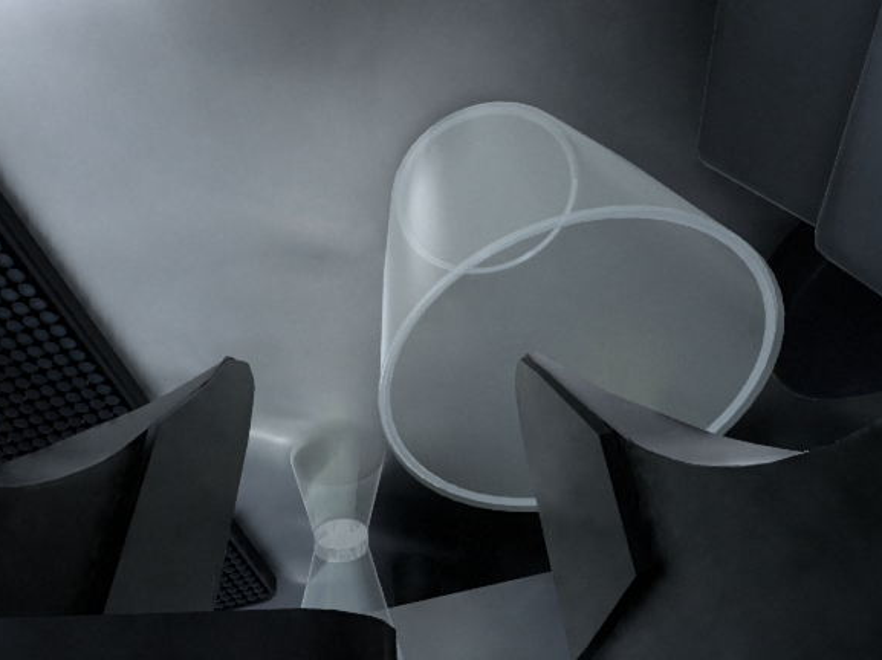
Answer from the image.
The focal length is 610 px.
Prompt: Would the gripper still be short of the small clear measuring cup @ (335, 488) after advancing 4.5 cm in the direction it points? (Y/N)
Response: N.

Prompt: Compare the surface at (185, 177) and the surface at (739, 121): which is nearer the fingertips?
Response: The surface at (185, 177).

Prompt: The small clear measuring cup @ (335, 488) sits on which side of the fingers, left or right?
Response: Left.

